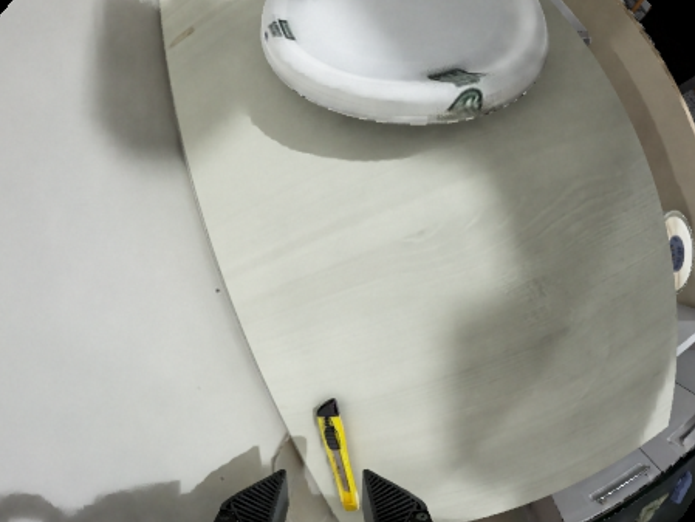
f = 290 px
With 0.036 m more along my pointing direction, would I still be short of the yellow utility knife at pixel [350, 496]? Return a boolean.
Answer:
true
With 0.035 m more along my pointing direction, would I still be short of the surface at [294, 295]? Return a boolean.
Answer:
true
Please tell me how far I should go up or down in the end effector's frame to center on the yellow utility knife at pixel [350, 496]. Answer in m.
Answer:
It's 0.071 m down.
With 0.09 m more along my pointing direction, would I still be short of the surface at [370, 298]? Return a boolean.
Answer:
false
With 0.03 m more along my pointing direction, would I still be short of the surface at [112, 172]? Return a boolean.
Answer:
false
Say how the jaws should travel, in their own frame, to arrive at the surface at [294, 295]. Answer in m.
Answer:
It's 0.022 m left, 0.112 m up and 0.062 m forward.
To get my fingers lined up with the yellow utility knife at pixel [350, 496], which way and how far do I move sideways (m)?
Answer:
From here, 0.022 m right.
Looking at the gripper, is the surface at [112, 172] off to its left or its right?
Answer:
Left, no doubt.
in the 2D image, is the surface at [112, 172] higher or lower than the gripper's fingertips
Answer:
In the 2D image, the surface at [112, 172] appears higher than the gripper's fingertips.
